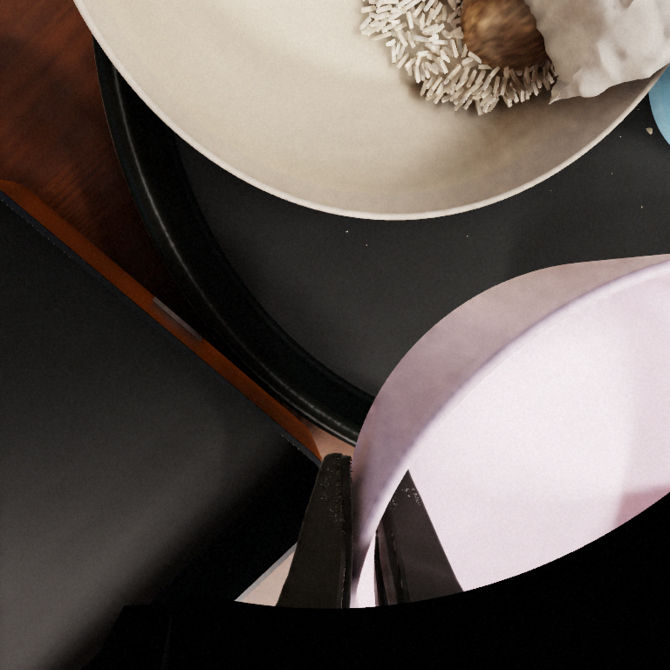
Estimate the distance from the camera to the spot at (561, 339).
Approximately 14.1 cm.

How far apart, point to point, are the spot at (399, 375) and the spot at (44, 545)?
Estimated: 23.7 cm.

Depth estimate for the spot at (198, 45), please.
I'd estimate 21.4 cm.

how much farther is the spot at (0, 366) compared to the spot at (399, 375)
Around 14.1 cm deeper.

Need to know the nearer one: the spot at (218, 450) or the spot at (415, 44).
Looks like the spot at (415, 44).

